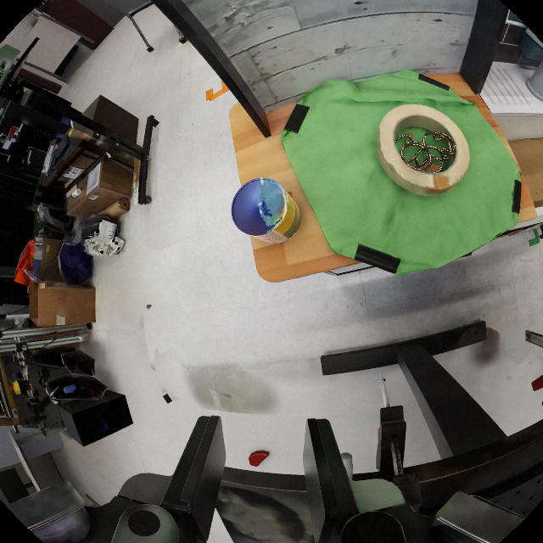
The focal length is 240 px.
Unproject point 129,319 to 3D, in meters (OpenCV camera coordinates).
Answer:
(-0.788, 0.266, 1.180)

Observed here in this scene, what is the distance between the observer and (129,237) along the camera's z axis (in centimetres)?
120.8

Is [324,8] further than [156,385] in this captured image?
No

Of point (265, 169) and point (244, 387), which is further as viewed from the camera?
point (244, 387)

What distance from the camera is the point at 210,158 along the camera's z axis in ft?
3.415

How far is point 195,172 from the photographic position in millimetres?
1066

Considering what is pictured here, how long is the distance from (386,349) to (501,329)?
1.578 feet

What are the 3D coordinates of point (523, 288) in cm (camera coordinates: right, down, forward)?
(94.6, 6.2, 56.6)

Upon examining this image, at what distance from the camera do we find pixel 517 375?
0.540 meters

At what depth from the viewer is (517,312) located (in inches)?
22.51

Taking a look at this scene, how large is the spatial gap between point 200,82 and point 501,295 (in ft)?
6.023

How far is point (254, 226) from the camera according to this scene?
0.813 ft

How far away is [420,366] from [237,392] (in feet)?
2.379

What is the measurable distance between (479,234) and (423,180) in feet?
0.317

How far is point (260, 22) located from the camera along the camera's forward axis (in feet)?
0.525

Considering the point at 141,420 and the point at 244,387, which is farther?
the point at 141,420

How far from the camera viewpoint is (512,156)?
0.614 feet
